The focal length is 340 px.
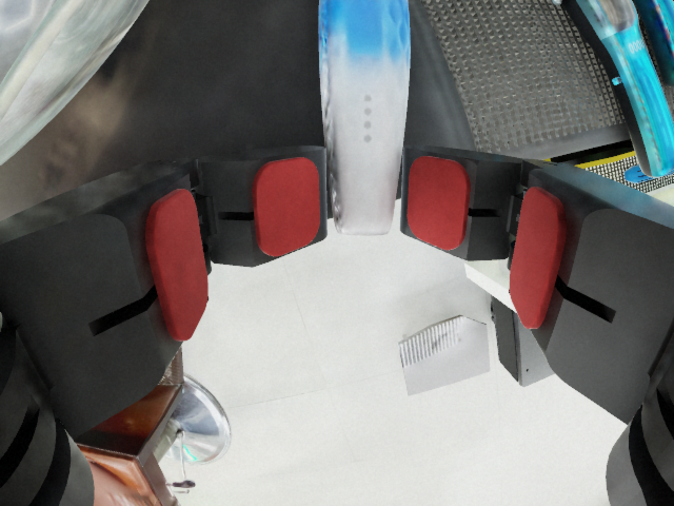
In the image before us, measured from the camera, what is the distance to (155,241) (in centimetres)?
6.1

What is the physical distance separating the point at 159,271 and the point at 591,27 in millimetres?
247

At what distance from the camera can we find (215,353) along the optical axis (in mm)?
1296

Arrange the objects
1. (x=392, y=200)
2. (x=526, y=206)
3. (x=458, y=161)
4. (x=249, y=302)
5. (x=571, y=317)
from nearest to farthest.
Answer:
1. (x=571, y=317)
2. (x=526, y=206)
3. (x=458, y=161)
4. (x=392, y=200)
5. (x=249, y=302)

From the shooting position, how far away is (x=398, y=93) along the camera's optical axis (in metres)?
0.129

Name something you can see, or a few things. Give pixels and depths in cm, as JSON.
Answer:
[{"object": "blue clipper", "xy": [632, 61], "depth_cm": 12.7}]

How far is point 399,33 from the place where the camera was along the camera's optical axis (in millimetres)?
124

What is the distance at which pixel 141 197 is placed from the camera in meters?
0.061

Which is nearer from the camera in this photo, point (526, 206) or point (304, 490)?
point (526, 206)

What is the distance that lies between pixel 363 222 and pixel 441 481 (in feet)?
5.989

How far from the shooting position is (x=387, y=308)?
1253 millimetres

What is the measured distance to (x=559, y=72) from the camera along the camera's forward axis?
162 mm

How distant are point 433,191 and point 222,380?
1.415 meters

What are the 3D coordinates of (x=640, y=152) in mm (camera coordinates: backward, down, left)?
(-156, -67, -201)

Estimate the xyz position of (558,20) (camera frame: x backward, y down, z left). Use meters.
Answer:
(-0.154, -0.152, -0.145)

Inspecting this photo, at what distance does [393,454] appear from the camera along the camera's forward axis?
138.7 centimetres
